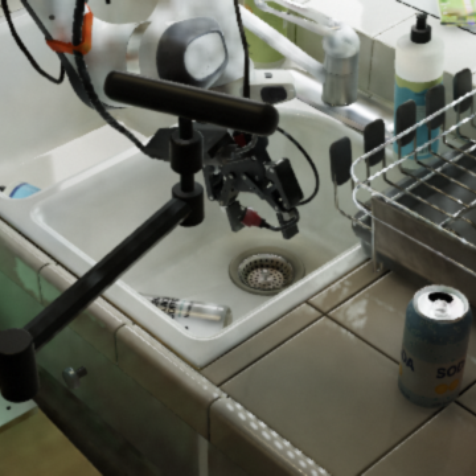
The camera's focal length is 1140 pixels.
The depth of the blue can seen at column 451, row 324 is 1.12 m.
From the viewpoint of this photo, the sink strainer seen at column 275, row 278 is 1.68 m away.
To grasp the sink strainer seen at column 275, row 278, the gripper must open about 0.08 m.
Side to side, the width of the blue can seen at column 451, row 324 is about 0.06 m.
